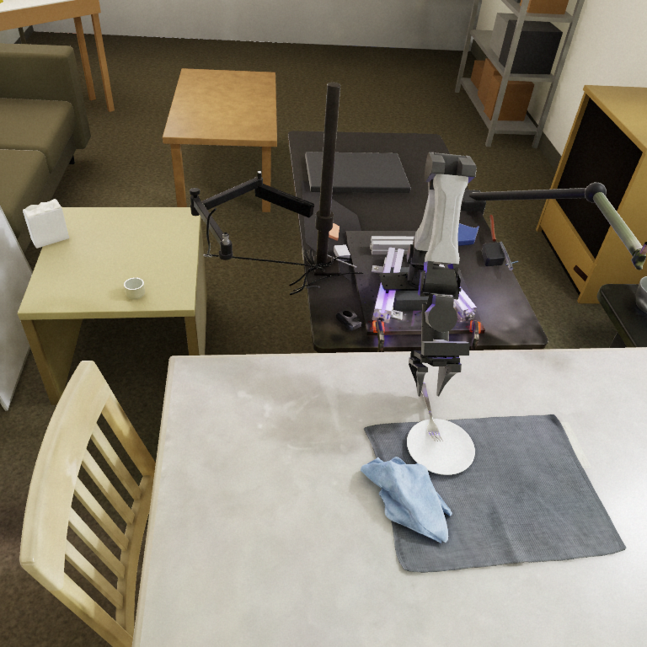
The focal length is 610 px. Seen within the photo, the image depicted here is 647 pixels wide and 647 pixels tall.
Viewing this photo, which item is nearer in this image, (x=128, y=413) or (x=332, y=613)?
(x=332, y=613)

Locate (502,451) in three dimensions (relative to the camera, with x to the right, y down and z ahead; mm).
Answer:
(372, 267, 1274)

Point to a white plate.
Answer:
(434,457)

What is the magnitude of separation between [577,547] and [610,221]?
2.808 ft

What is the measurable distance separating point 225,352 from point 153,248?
520 mm

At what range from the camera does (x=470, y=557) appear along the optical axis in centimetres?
109.6

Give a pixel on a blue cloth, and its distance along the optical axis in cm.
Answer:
(405, 500), 112.6 cm

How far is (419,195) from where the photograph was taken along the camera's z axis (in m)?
2.079

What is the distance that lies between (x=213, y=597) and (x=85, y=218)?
1.731 m

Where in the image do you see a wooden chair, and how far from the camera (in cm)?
(44, 547), 94.9 cm

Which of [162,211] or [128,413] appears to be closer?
[128,413]

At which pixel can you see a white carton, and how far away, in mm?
[44, 227], 2151 mm

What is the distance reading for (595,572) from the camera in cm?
109.4

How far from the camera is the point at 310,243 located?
71.80 inches

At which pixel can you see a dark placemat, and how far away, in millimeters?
(525,473), 1237 millimeters

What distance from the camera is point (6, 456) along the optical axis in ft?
6.767

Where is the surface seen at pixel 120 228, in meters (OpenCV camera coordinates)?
(-0.764, -0.356, 2.302)

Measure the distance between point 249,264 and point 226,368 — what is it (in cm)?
158.9

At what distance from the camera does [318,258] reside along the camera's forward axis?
1708 mm

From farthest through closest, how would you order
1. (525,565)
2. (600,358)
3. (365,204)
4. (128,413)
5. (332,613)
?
1. (128,413)
2. (365,204)
3. (600,358)
4. (525,565)
5. (332,613)

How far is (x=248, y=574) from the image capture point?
3.446ft

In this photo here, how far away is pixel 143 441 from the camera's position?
7.034 ft
